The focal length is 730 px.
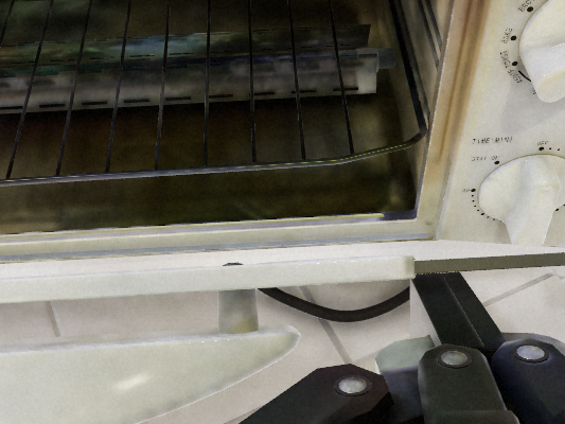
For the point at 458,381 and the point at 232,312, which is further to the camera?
the point at 232,312

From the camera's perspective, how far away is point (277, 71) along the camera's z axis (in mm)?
365

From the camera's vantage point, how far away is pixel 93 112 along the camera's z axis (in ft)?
1.266

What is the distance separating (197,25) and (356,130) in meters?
0.126

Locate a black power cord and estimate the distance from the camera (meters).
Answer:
(271,290), 0.339 meters

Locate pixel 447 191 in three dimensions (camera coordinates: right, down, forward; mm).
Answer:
(67, -8, 299)

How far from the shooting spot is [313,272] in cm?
15.3

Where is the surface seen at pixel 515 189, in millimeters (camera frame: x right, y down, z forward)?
(92, -9, 288)

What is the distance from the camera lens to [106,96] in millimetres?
369

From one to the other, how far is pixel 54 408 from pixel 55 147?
23.9 cm

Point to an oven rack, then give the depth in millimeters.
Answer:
[173, 172], 298 millimeters

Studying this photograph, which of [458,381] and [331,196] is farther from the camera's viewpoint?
[331,196]

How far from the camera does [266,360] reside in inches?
6.23

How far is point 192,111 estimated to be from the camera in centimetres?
38.4

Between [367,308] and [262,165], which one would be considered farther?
[367,308]

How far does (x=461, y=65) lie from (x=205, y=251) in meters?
0.130

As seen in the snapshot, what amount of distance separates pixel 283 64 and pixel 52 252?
0.467ft

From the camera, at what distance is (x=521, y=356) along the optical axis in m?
0.122

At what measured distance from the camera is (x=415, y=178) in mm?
343
